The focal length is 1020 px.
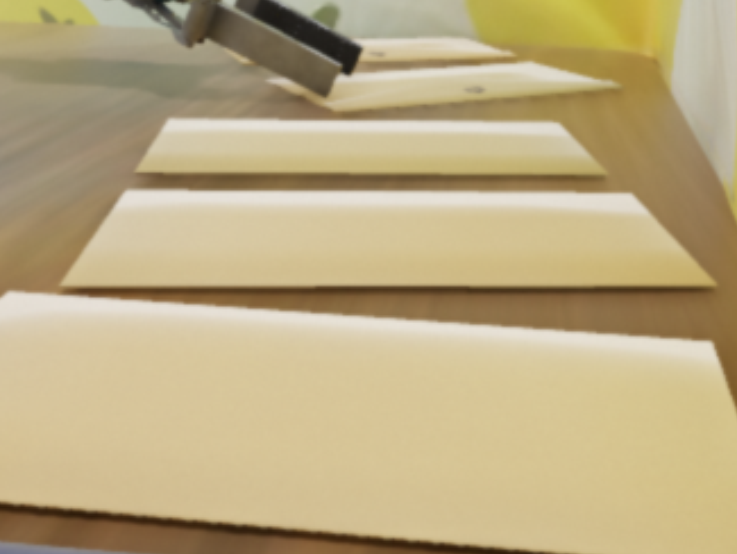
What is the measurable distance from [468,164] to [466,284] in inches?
6.04

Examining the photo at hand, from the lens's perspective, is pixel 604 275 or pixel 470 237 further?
pixel 470 237

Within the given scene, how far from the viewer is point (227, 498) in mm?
210

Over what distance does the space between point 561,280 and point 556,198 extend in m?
0.096

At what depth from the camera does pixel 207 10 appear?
0.587 m

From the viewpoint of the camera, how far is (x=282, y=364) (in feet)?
0.884

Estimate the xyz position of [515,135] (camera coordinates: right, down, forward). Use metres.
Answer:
(0.077, -0.074, 0.527)

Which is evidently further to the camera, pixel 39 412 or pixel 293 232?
pixel 293 232

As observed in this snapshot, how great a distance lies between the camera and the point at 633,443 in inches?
9.07

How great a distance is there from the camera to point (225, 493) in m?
0.212

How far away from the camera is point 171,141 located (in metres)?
0.501

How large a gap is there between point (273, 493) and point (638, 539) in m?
0.075

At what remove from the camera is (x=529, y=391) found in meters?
0.255

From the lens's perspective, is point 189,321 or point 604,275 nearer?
point 189,321

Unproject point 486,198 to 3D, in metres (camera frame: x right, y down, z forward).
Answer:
(0.049, -0.032, 0.417)

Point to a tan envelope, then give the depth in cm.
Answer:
[443, 85], 64.9 cm

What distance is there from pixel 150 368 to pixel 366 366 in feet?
0.183

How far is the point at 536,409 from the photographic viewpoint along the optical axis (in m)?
0.246
